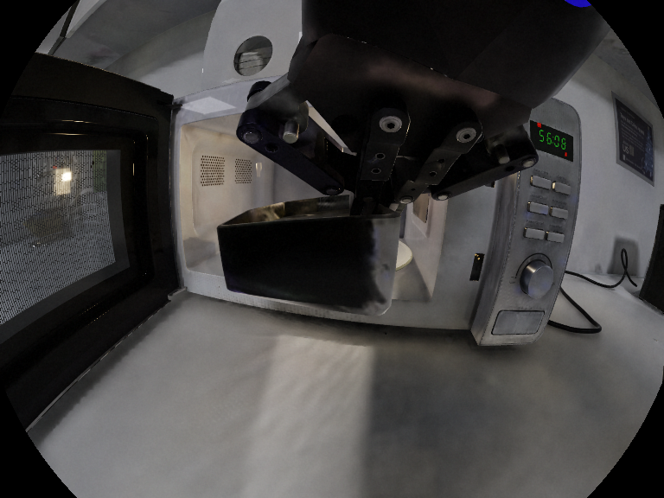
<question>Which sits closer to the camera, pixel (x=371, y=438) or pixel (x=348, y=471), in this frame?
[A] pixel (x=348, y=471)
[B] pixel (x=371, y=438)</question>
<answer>[A] pixel (x=348, y=471)</answer>
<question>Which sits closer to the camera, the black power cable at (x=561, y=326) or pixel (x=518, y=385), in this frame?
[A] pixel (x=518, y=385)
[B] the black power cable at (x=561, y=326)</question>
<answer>[A] pixel (x=518, y=385)</answer>
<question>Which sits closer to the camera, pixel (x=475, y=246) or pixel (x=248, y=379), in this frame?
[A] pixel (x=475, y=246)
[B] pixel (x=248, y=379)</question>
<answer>[B] pixel (x=248, y=379)</answer>
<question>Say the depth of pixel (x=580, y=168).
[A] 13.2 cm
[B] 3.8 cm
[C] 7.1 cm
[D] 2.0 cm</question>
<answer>[A] 13.2 cm</answer>
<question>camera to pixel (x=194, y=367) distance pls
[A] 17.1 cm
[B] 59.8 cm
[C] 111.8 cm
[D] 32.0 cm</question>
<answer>[A] 17.1 cm</answer>
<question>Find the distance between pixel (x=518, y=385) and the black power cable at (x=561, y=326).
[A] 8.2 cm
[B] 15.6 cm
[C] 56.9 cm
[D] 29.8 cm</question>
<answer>[B] 15.6 cm</answer>
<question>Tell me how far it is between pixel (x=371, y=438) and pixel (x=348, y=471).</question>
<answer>2.9 cm.</answer>
